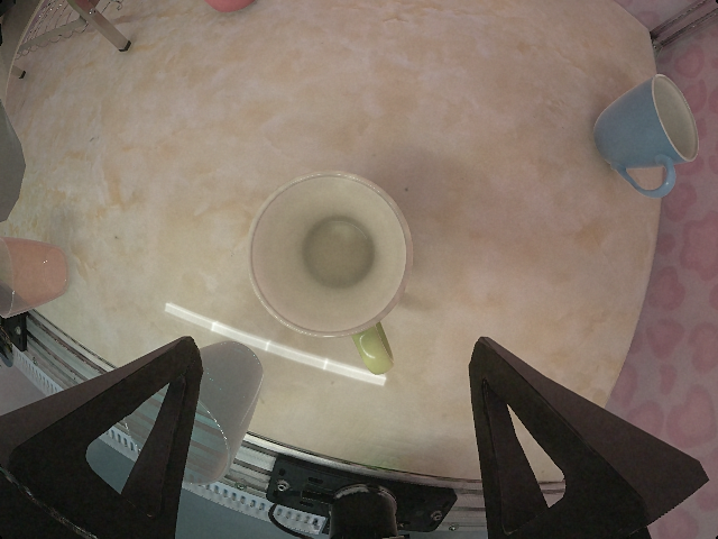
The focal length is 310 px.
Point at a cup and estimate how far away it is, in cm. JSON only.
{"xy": [339, 235], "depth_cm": 24.0}
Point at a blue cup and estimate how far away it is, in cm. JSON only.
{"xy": [656, 142], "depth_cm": 15.4}
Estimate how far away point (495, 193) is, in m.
0.24
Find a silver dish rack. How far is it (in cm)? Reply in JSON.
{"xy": [108, 33], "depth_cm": 18.3}
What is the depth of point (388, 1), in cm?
22.9
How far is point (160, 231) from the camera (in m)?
0.24
